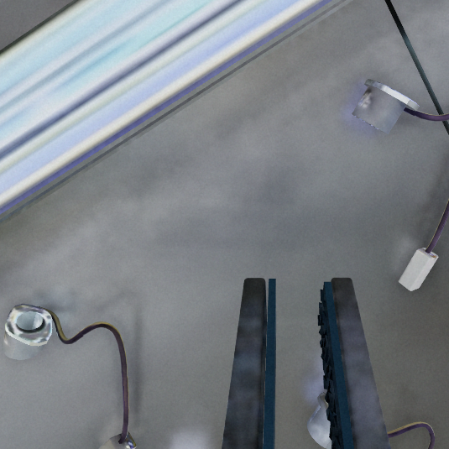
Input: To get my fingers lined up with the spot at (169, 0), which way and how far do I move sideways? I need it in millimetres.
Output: About 31 mm left.
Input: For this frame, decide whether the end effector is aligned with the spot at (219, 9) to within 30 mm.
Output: no
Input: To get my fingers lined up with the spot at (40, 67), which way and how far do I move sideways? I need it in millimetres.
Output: My estimate is 62 mm left.
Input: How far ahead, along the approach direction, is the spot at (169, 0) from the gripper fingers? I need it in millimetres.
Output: Approx. 25 mm.
